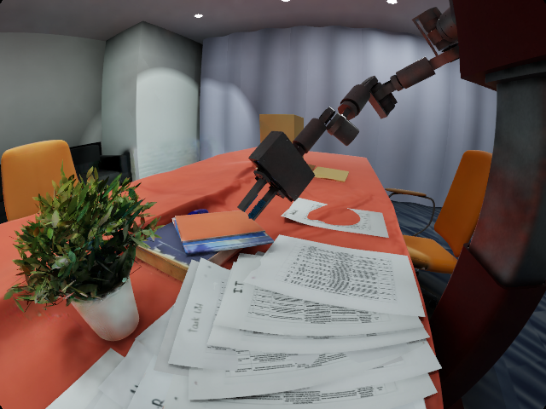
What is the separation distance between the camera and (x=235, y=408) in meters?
0.185

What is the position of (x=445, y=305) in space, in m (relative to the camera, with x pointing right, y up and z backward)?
(0.307, -0.180, -0.308)

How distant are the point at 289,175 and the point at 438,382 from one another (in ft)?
1.561

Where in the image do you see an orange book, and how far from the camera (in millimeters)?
[231,227], 537 millimeters

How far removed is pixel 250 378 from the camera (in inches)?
8.75

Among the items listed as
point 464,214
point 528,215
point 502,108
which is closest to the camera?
point 528,215

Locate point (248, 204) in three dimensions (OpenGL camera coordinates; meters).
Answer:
(-0.051, -0.001, -0.484)

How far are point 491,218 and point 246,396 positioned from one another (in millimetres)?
403

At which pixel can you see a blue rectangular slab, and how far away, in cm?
[259,237], 51.8 cm

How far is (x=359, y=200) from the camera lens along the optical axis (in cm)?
93.2

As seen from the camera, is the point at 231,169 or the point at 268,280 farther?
the point at 231,169

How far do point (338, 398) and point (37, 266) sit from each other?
1.229 ft

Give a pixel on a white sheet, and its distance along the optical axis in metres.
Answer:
(368, 278), 0.423 metres

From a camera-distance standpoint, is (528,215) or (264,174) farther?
(264,174)

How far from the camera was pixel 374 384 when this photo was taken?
0.681 ft

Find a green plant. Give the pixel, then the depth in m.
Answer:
(119, 317), 0.244 m

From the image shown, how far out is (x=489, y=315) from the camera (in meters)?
0.194

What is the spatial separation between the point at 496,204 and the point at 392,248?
347mm

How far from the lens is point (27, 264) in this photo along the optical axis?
0.159 meters

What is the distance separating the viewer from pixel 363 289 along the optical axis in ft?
1.280

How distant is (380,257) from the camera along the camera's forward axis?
1.617 ft
